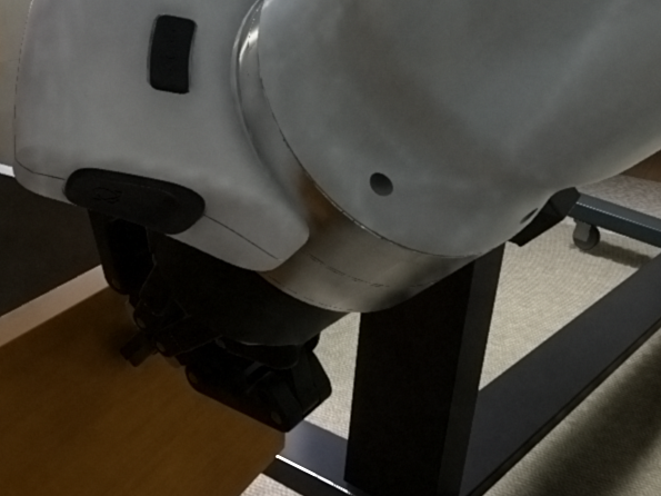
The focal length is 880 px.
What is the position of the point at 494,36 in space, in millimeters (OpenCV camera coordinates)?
(29, -36, 155)

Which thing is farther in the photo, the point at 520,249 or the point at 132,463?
the point at 520,249

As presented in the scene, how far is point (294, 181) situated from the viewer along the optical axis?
0.210 m

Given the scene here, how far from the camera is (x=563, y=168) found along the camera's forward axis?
177 mm

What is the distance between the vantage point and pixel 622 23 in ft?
0.470

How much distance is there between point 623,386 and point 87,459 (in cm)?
99.5

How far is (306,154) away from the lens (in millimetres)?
204

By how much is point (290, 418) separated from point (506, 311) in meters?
1.157

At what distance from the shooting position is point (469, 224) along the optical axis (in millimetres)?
207

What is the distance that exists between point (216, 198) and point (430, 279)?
0.200ft

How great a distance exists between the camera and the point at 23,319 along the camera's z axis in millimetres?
361

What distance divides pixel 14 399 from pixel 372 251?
0.656 ft

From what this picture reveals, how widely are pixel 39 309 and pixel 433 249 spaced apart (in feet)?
0.697

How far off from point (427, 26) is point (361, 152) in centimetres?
3.9

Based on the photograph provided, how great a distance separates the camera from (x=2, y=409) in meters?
0.349

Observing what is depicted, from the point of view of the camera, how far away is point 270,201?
213 millimetres

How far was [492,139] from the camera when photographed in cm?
17.2

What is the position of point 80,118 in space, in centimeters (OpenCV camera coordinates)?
(-5.5, -2.8, 21.0)

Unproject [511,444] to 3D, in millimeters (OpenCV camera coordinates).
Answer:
(196, 212, 924)
